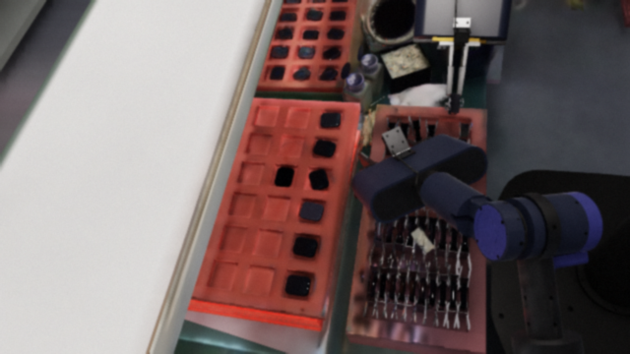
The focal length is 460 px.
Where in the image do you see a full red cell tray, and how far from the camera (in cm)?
(337, 86), 113.3 cm

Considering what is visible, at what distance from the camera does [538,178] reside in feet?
4.25

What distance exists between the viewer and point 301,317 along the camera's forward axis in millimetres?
790

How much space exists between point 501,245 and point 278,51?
92.8 cm

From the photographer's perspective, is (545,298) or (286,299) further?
(286,299)

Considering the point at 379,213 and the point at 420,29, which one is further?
the point at 420,29

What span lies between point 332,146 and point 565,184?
746 mm

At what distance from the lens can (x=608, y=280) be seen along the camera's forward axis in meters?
1.04

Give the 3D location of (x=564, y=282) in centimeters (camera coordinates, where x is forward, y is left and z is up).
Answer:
(115.1, -61.8, -26.2)

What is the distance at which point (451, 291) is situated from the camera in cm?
75.8

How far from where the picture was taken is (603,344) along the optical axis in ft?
3.52

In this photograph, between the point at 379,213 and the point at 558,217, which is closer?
the point at 558,217

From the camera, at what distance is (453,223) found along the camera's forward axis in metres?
0.48

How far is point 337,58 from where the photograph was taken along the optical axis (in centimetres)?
119.5

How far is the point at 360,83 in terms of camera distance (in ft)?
3.40

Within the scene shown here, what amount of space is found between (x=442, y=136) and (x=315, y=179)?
12.41 inches

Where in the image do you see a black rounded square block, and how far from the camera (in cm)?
(325, 146), 92.8 cm

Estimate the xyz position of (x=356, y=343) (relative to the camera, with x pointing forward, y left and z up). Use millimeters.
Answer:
(854, -77, -307)

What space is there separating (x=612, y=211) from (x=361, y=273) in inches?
31.87
